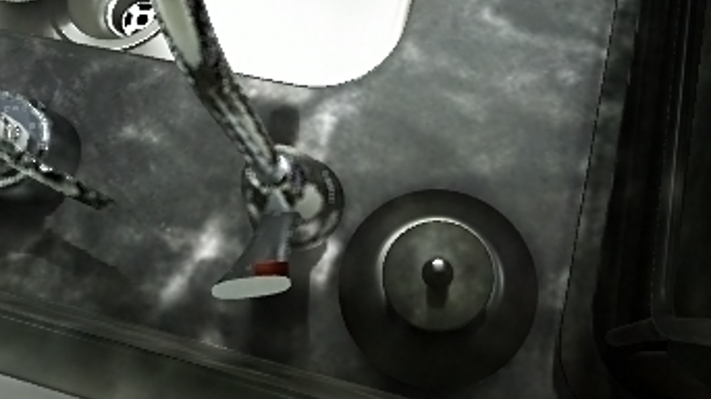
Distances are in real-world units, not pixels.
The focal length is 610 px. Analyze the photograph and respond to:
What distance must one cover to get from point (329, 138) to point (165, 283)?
0.097m

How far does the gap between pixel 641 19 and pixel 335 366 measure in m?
0.202

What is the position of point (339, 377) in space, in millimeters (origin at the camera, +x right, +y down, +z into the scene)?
(-6, 72, 252)

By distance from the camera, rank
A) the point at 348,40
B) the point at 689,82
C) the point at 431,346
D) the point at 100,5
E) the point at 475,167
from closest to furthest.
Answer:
1. the point at 689,82
2. the point at 431,346
3. the point at 475,167
4. the point at 348,40
5. the point at 100,5

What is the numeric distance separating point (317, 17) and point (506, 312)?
302 mm

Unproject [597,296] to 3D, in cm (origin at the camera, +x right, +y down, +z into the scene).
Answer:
(9.6, 3.8, 24.5)

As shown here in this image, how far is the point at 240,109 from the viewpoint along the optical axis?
16.4 cm

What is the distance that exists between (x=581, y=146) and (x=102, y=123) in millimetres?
221

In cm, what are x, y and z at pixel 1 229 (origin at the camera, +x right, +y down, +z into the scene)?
(-16.5, 1.4, 28.5)

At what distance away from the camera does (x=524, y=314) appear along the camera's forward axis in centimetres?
24.0

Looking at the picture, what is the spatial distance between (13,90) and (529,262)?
0.259 m

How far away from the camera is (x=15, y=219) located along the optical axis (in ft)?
0.936

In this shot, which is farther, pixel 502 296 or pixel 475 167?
pixel 475 167

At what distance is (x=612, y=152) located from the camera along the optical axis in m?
0.245

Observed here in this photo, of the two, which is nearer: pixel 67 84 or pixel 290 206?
pixel 290 206

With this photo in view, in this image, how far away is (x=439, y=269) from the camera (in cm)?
20.3

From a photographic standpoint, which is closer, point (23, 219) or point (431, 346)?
point (431, 346)

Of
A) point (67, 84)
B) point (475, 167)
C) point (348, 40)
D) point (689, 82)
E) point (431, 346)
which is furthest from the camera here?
point (348, 40)

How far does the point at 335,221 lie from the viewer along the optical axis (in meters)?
0.264

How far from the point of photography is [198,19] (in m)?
0.136

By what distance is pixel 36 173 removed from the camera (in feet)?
0.544

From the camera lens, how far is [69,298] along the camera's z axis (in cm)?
27.3
